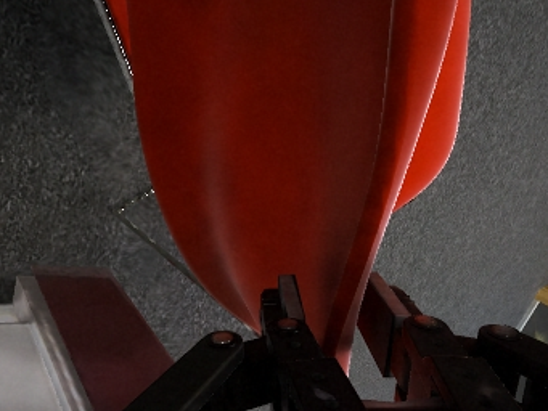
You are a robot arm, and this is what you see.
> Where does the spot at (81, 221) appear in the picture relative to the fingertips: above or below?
Above
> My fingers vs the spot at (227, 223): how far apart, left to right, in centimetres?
Left 4.0cm
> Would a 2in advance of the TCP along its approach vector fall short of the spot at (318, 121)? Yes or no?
No
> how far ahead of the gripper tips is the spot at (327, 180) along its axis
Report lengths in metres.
Approximately 0.012m
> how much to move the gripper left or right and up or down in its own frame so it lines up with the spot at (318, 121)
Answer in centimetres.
Left 0.2cm, up 6.3cm
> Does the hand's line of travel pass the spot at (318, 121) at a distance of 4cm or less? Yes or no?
No
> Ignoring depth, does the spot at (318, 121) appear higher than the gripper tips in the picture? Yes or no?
Yes
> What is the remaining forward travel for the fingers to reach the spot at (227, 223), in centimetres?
Approximately 10.8cm
